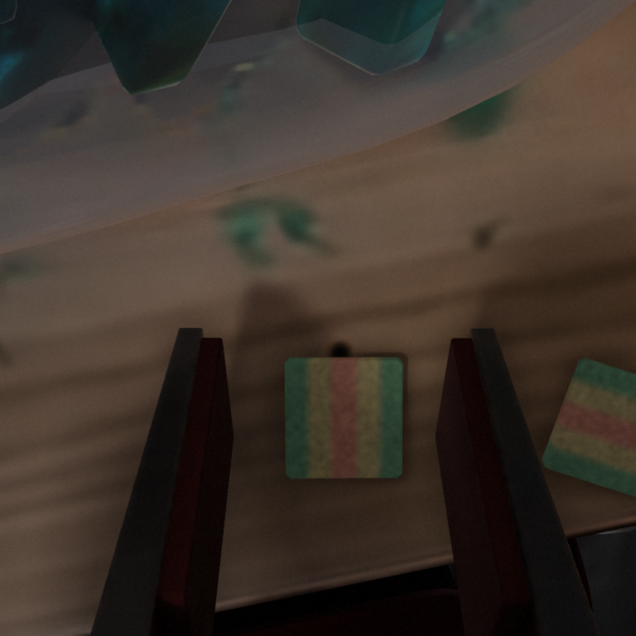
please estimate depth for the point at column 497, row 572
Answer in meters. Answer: 0.082 m.
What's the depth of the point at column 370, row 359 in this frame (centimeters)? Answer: 13.0 cm.
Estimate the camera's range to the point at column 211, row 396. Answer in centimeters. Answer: 10.1 cm.
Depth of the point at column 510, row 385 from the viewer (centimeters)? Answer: 10.2 cm.
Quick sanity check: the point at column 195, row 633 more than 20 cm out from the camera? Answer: No.
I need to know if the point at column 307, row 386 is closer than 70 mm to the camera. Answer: No.
